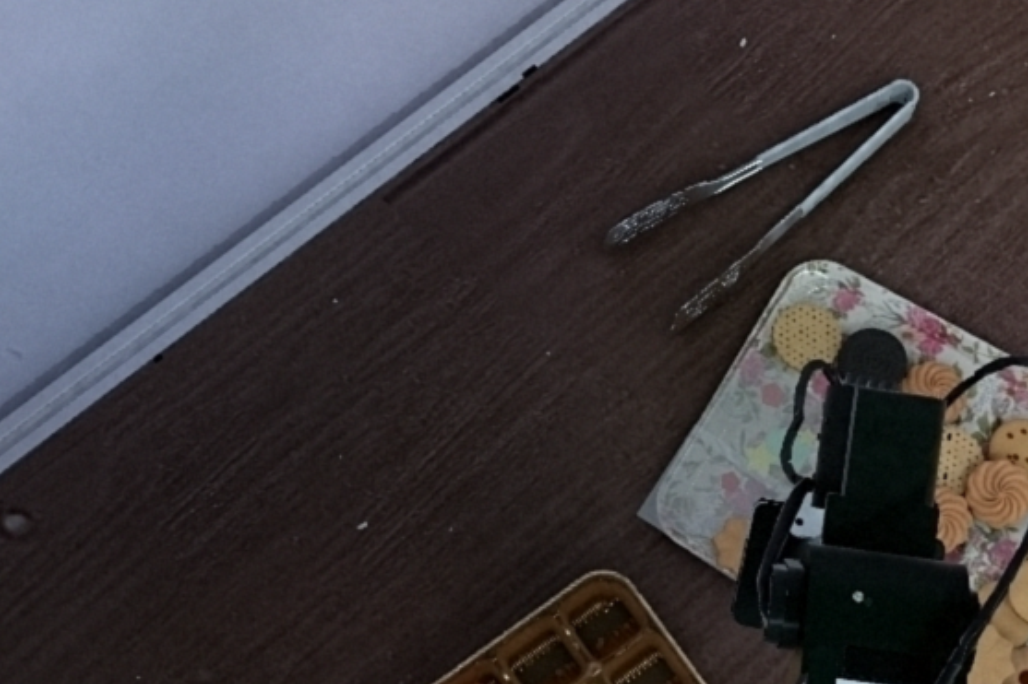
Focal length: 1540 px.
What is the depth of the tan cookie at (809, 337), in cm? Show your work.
Real span ≈ 4.7 cm
Opposite edges: (771, 337), (841, 337)
Span in pixels = 841 − 771 = 70 px
Depth = focal length × real span / span in pixels = 1540 × 4.7 / 70 = 103.4 cm
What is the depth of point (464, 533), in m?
0.981
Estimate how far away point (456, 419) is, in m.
1.005
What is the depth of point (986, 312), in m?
1.032
